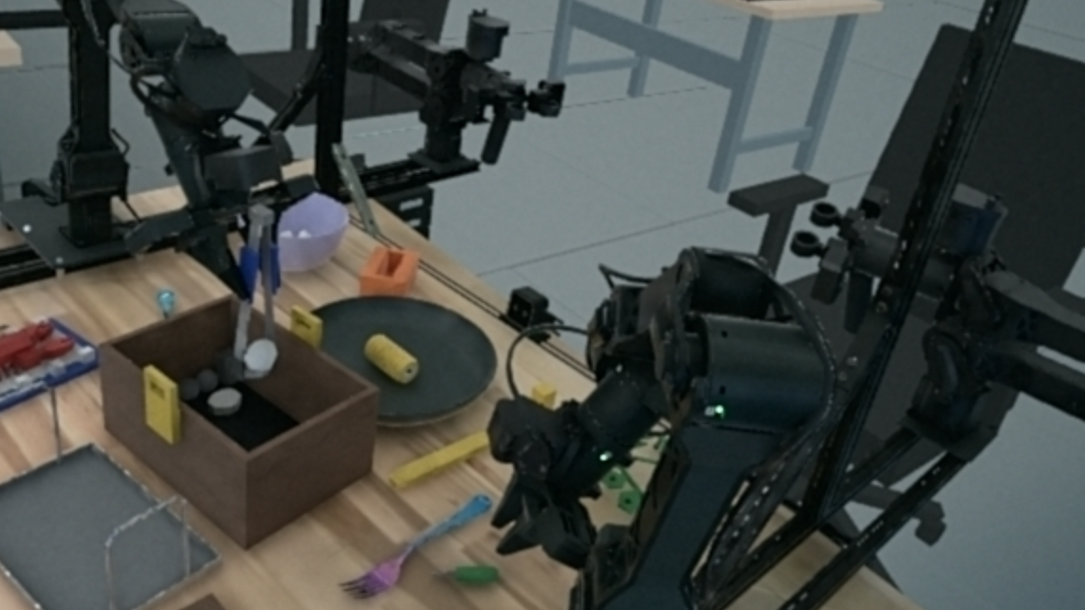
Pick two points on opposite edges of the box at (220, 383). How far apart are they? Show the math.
Physical size ≈ 25.5 cm
Edge pixels: (164, 318), (322, 501)
Size in pixels = √((322 - 164)² + (501 - 318)²) = 242 px
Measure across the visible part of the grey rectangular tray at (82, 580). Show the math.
Physical size ≈ 15.0 cm
Edge pixels: (2, 575), (122, 468)
Size in pixels = √((122 - 2)² + (575 - 468)²) = 161 px
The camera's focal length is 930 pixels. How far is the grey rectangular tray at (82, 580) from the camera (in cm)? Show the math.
Depth = focal length · physical size / size in pixels = 930 · 15.0 / 161 = 86.6 cm
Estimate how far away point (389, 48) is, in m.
1.687
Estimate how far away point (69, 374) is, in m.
1.026
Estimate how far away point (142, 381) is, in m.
0.877
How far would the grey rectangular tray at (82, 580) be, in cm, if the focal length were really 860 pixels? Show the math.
Depth = focal length · physical size / size in pixels = 860 · 15.0 / 161 = 80.1 cm
